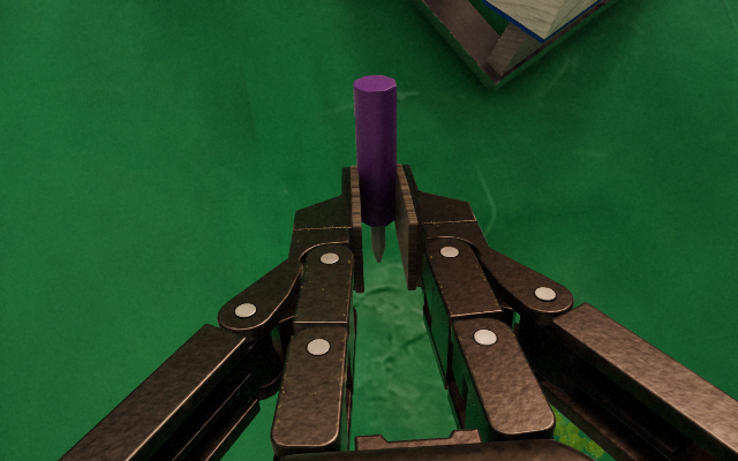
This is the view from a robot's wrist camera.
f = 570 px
**Question:** the surface at (660, 401) further from lens than the pin near (377, 91)
**Answer:** No

**Question:** How far away does the surface at (640, 423) sit from the point where this was shot? In cm, please.
**Answer:** Approximately 9.3 cm

**Question:** Which is nearer to the camera, would you say: the surface at (317, 63) or the surface at (601, 380)?
**Answer:** The surface at (601, 380)

